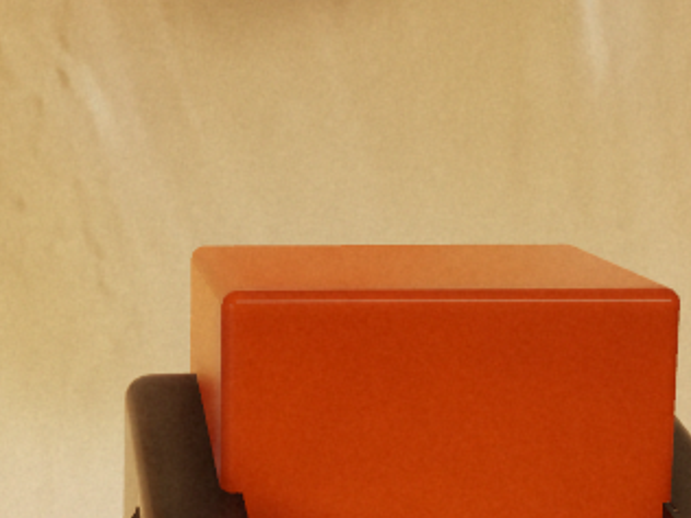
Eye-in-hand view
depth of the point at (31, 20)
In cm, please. Depth: 30.7 centimeters.
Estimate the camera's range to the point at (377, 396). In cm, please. The point at (377, 396) sits about 13.9 centimeters away.
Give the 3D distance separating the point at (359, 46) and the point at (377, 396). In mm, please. That's roughly 184 millimeters.
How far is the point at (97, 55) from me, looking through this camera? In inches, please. Close to 12.2 inches.
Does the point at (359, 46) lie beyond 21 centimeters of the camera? yep
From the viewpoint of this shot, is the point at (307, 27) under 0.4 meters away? yep
